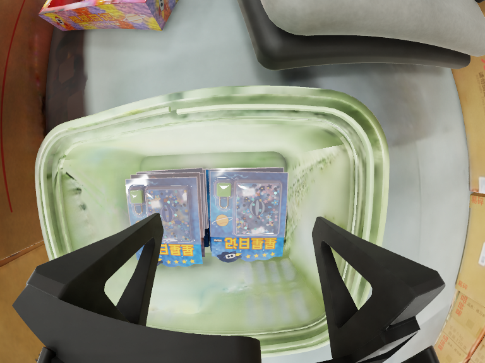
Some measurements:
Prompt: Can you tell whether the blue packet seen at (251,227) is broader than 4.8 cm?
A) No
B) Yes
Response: B

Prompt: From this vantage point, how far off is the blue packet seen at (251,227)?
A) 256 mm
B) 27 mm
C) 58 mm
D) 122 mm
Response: A

